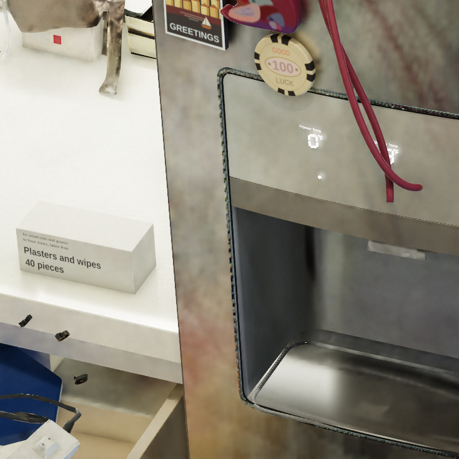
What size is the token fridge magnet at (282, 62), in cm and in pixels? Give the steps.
Actual span ≈ 6.1 cm
Edges: (260, 40), (309, 88)
Span in the image = √((309 - 260)² + (88 - 40)²) = 69 px
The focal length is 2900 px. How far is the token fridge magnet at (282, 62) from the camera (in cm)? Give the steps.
Distance from the camera = focal length × actual span / span in the image = 2900 × 6.1 / 69 = 256.4 cm
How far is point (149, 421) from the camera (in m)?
3.09
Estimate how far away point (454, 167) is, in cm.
258.8
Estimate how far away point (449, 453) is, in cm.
276.3
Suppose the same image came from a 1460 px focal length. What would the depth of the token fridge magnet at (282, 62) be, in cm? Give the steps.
Distance from the camera = focal length × actual span / span in the image = 1460 × 6.1 / 69 = 129.1 cm
